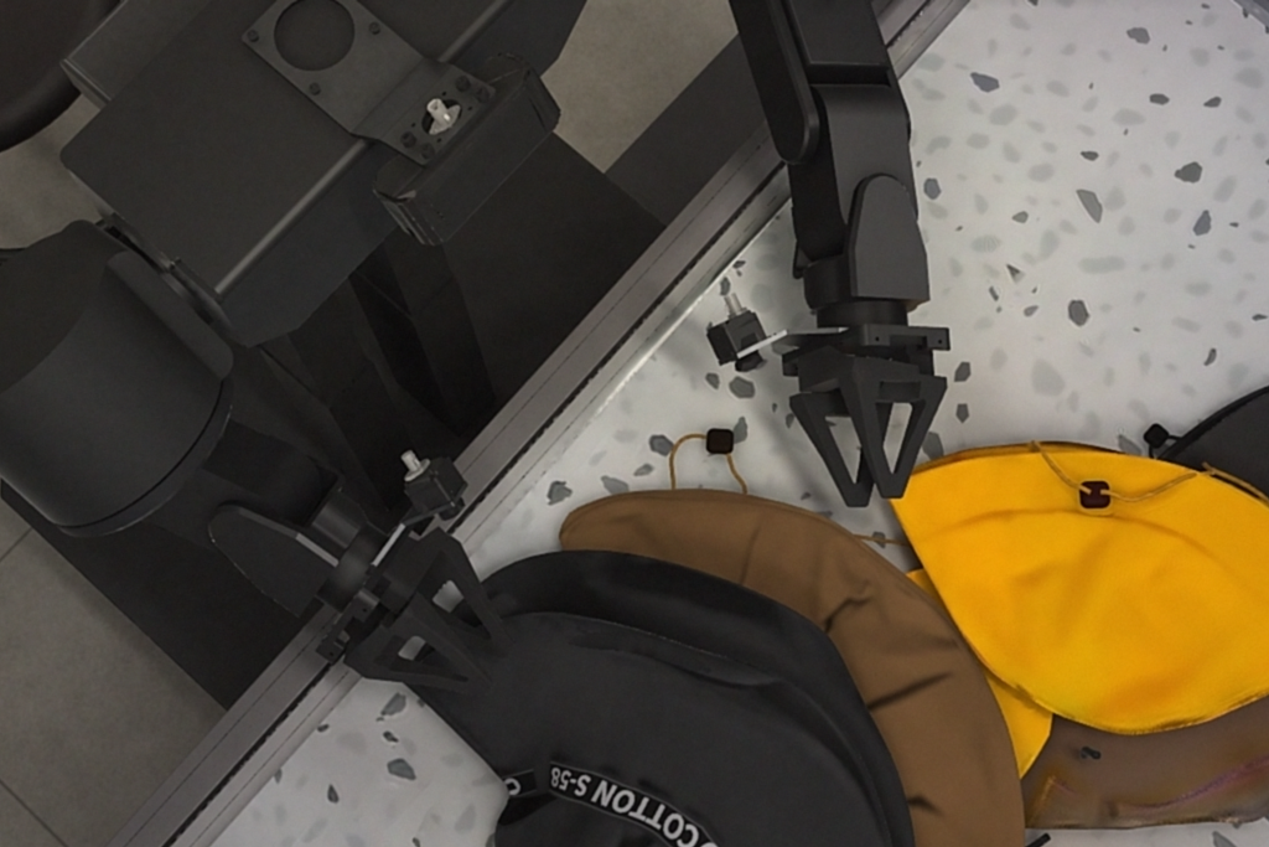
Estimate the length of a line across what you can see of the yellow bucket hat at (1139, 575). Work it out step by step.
Real span ≈ 19.5 cm
Opposite edges: (1085, 444), (1200, 722)
Span in pixels = √((1200 - 1085)² + (722 - 444)²) = 301 px
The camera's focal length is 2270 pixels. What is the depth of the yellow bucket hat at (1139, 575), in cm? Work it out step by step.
Distance = focal length × real span / span in pixels = 2270 × 19.5 / 301 = 147.1 cm
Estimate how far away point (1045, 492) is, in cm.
147.7
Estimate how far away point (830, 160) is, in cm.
140.4
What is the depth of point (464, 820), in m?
1.519
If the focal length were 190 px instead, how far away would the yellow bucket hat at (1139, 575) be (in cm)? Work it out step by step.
Distance = focal length × real span / span in pixels = 190 × 19.5 / 301 = 12.3 cm
